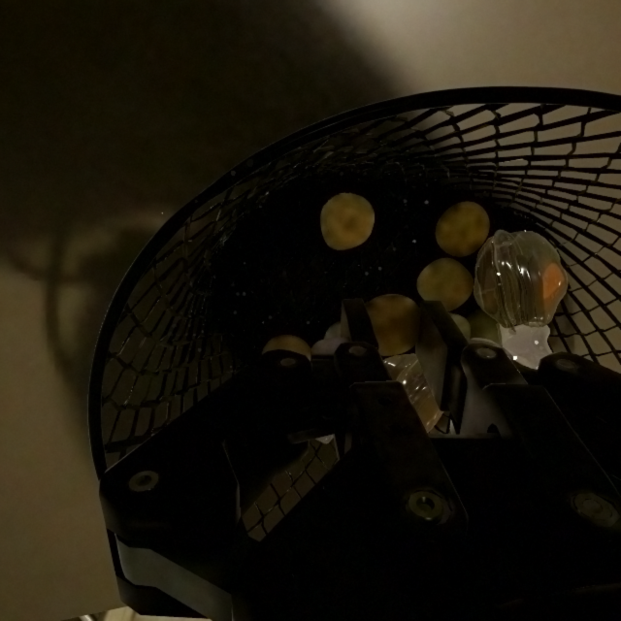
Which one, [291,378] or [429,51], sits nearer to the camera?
[291,378]

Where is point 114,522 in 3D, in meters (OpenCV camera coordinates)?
(-0.033, 0.035, 0.080)

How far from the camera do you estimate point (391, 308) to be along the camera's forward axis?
0.547 ft

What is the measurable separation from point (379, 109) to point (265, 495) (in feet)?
0.775

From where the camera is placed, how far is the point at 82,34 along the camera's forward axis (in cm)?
18.6

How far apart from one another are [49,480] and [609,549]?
28.3 centimetres

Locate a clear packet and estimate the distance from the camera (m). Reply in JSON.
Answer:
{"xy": [507, 285], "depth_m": 0.203}

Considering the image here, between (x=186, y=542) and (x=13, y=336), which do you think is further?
(x=13, y=336)

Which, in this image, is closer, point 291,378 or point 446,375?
point 291,378

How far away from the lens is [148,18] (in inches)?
7.28

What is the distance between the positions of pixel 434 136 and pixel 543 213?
2.16 inches

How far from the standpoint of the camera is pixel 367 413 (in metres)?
0.094

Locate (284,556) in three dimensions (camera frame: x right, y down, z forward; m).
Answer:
(-0.004, 0.037, 0.072)

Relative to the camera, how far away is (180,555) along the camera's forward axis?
0.259ft

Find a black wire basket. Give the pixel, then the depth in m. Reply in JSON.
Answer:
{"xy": [229, 243], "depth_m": 0.215}

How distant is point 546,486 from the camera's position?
78mm

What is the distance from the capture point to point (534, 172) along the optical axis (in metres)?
0.211

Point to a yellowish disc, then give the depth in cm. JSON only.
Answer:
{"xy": [467, 234], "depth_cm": 21.1}

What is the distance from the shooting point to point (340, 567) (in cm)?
7.0

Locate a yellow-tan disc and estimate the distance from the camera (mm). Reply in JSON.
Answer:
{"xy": [353, 229], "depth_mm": 208}

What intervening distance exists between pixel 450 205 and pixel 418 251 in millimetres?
25
